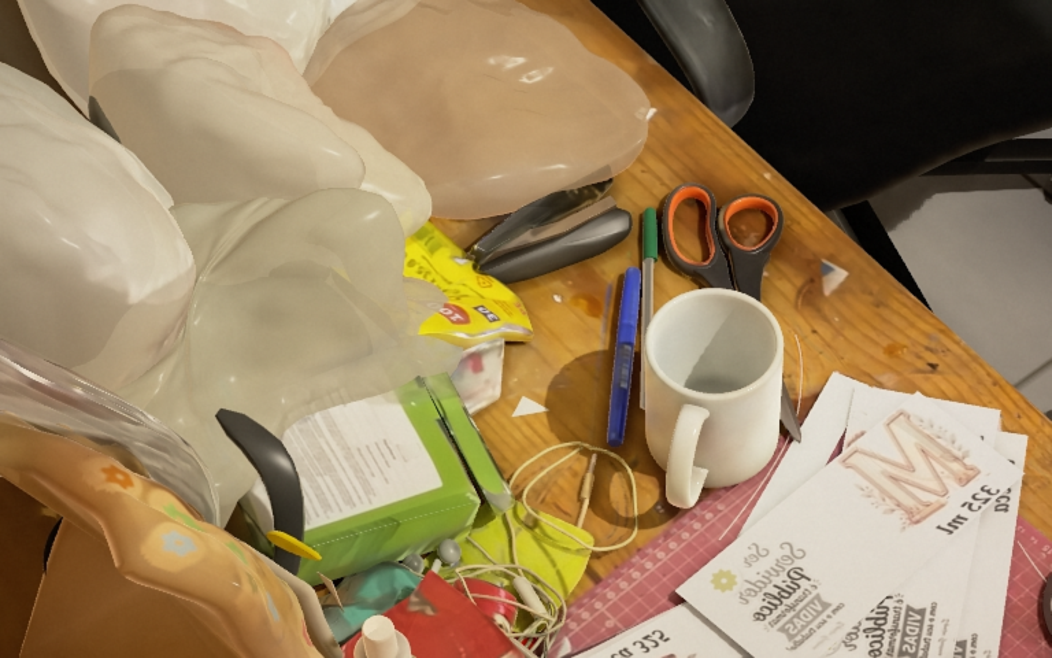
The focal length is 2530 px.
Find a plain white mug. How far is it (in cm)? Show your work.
Location: (692, 337)
Endpoints: (713, 287), (713, 487)
Size in the image = 487 - 287 = 200 px
True size ≈ 12.4 cm
Depth = focal length · true size / size in the image = 2530 · 12.4 / 200 = 156.9 cm
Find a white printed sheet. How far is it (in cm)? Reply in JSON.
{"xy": [774, 577], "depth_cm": 150.9}
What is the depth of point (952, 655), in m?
1.475
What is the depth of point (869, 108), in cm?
207.2
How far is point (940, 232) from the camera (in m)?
2.671
